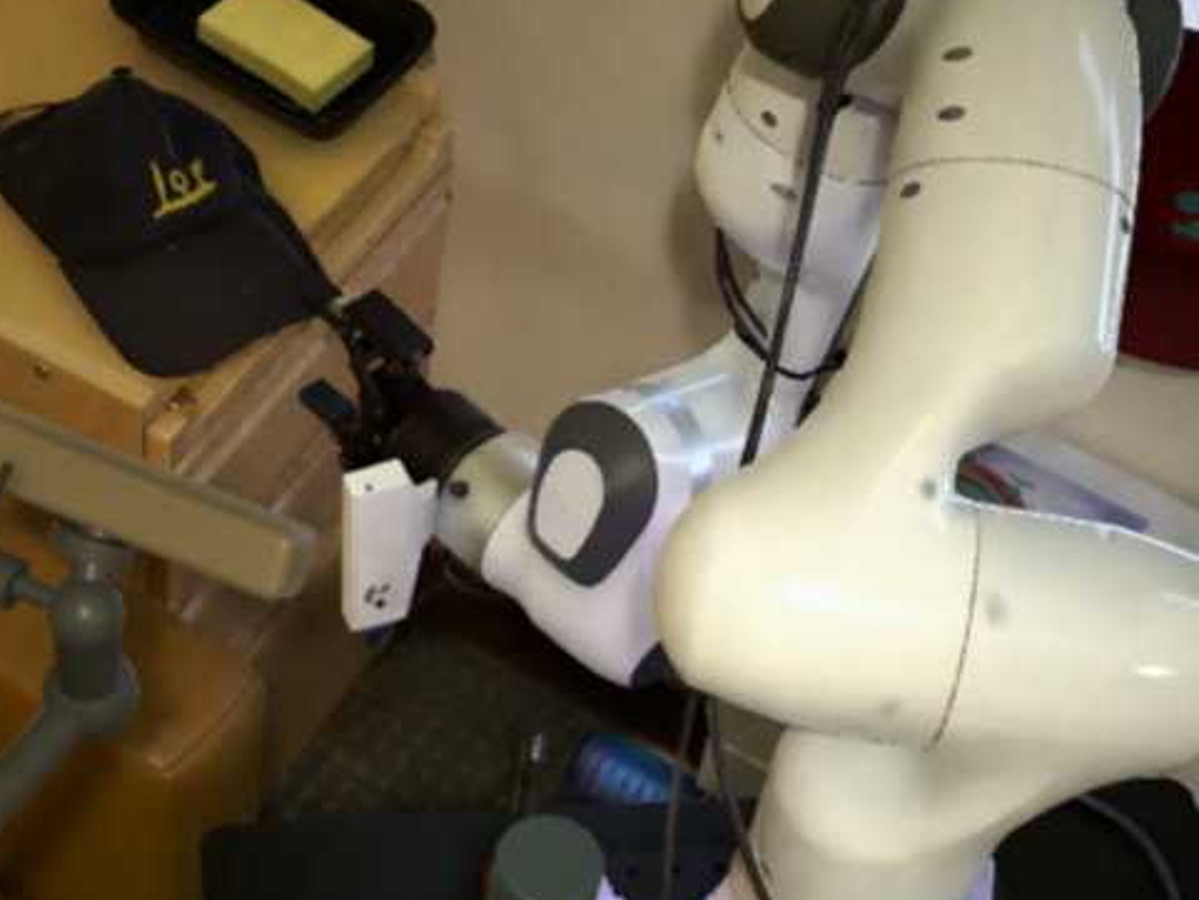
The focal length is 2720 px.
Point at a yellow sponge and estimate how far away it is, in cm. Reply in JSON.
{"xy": [240, 23], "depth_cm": 199.9}
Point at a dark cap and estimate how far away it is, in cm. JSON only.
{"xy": [208, 255], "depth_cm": 182.2}
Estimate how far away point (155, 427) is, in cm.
180.9
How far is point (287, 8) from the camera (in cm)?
201.1
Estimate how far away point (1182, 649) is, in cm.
113.7
